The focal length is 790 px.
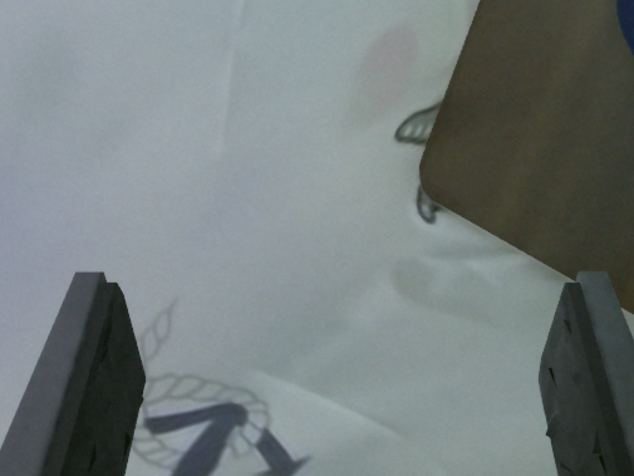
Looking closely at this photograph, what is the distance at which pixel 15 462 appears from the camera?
3.63 inches

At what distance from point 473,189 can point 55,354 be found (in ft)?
1.847

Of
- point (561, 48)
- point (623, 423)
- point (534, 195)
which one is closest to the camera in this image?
point (623, 423)

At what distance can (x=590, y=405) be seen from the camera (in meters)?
0.098

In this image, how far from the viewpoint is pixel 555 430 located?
0.116 metres

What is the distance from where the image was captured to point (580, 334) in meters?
0.104

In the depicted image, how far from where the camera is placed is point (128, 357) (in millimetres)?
119

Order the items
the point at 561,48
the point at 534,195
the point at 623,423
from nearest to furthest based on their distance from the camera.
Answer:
the point at 623,423 → the point at 561,48 → the point at 534,195

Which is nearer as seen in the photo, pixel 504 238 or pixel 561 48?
pixel 561 48

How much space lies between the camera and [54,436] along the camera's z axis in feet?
0.313

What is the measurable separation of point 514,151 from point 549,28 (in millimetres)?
96

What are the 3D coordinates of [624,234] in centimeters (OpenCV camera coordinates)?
(22.8, -0.3, 57.5)

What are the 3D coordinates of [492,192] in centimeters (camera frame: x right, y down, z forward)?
(14.2, -3.6, 63.0)

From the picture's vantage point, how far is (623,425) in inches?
3.67

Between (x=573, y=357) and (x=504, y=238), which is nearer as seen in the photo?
(x=573, y=357)

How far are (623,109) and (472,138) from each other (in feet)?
0.396

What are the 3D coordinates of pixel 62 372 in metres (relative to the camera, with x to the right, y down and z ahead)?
(-0.032, 0.017, 0.101)

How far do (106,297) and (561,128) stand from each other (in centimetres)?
52.2

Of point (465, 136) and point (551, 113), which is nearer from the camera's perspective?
point (551, 113)

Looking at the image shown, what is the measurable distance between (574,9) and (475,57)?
0.084 meters

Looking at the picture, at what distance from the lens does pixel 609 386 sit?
3.86 inches

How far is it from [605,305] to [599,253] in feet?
1.692

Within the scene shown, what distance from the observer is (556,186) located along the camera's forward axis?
59.6 centimetres
